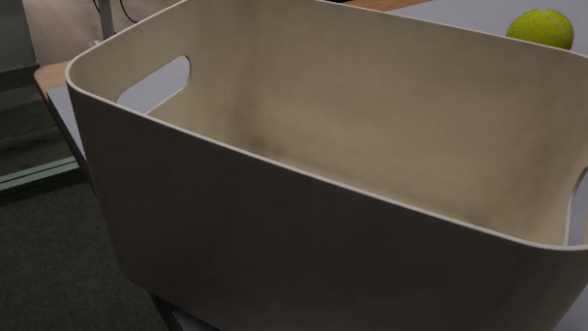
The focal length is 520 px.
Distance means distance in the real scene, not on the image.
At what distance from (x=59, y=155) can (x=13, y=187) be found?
0.226 metres

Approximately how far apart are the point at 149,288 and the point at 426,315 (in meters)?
0.174

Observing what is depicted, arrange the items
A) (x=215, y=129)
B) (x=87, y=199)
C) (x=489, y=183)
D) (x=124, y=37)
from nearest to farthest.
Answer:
(x=124, y=37)
(x=489, y=183)
(x=215, y=129)
(x=87, y=199)

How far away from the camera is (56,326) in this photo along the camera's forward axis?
3.295ft

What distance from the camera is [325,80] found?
1.274 feet

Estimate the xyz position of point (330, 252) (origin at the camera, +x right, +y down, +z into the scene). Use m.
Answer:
(0.014, 0.036, 0.221)

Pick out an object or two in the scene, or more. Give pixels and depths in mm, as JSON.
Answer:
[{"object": "white plastic bin", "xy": [306, 252], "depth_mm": 228}]

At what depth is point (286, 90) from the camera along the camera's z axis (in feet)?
1.329

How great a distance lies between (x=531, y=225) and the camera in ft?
1.165

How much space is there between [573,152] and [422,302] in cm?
16.3

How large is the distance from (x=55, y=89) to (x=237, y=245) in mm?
383

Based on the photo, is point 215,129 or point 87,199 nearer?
point 215,129

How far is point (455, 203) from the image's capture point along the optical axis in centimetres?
39.1

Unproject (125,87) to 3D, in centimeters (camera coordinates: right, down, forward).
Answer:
(-10.5, -4.8, 31.5)

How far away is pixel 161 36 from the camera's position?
0.336 meters

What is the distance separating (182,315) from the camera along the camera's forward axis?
321 mm

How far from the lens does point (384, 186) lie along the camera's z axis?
0.410 m

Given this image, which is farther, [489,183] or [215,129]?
[215,129]
